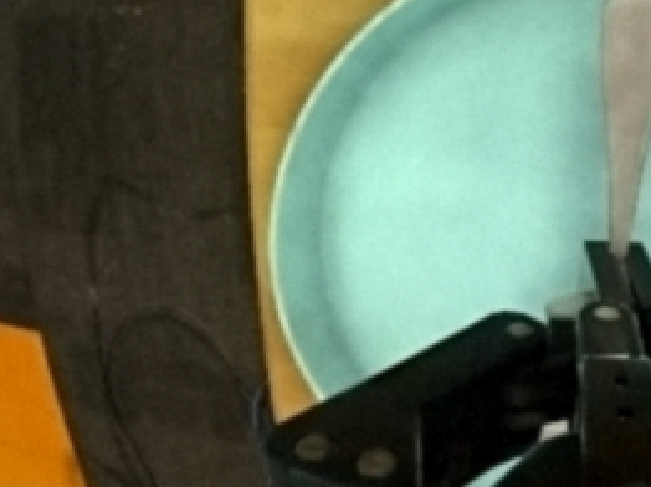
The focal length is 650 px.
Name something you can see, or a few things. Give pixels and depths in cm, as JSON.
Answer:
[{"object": "silver spoon", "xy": [629, 137], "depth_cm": 13.6}]

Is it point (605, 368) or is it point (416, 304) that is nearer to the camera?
point (605, 368)

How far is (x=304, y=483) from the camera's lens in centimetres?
8.7

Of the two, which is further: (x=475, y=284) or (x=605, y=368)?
(x=475, y=284)

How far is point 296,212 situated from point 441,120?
0.163 ft

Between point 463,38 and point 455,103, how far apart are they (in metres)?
0.018

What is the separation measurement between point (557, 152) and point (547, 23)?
0.121ft

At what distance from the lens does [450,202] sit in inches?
7.39

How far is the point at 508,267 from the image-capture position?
7.50 inches

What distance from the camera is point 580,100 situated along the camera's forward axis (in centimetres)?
16.7

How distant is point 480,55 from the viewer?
0.558 ft

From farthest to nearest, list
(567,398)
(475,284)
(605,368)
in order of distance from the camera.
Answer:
(475,284) → (567,398) → (605,368)

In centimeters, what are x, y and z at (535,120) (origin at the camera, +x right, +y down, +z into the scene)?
(5.8, -3.4, 17.2)

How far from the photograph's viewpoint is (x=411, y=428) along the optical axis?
0.094 m

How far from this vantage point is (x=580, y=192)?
0.176 metres

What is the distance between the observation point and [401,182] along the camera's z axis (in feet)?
0.622

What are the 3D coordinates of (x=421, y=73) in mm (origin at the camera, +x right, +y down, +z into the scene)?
(26, -47, 176)

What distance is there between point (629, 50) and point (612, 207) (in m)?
0.038
